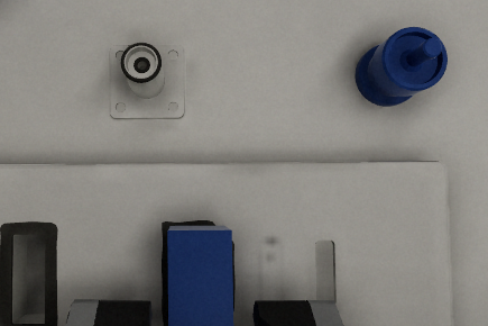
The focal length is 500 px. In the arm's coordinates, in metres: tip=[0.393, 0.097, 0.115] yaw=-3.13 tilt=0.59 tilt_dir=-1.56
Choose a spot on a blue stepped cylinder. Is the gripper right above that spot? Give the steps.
Blue stepped cylinder: at (394, 70)
Where the gripper would land: (199, 300)
Error right in the image ≈ 0.041 m
Error up in the image ≈ 0.051 m
Image right, in the arm's axes = (cos(yaw), sin(yaw)) = (cos(-3.13), sin(-3.13)) = (-1.000, -0.012)
Image up, in the arm's axes = (-sin(yaw), cos(yaw)) = (0.012, -1.000)
Move = error right · image right + error up · image up = 0.041 · (-1.000, -0.012) + 0.051 · (0.012, -1.000) = (-0.040, -0.051) m
New position = tip + move = (0.393, 0.097) + (-0.040, -0.051) = (0.353, 0.046) m
Length of the move = √((-0.040)² + (-0.051)²) = 0.065 m
Lined up (within 0.02 m)? 0.065 ≥ 0.02, so no
